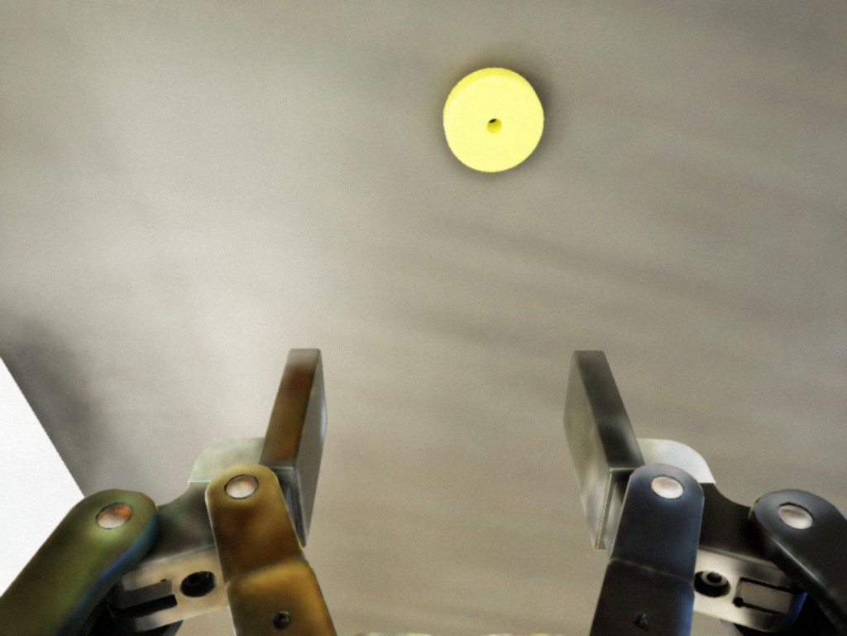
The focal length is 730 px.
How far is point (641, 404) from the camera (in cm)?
34.0
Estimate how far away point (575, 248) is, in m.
0.29
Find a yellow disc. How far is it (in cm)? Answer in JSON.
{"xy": [478, 144], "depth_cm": 25.3}
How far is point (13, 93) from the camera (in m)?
0.25
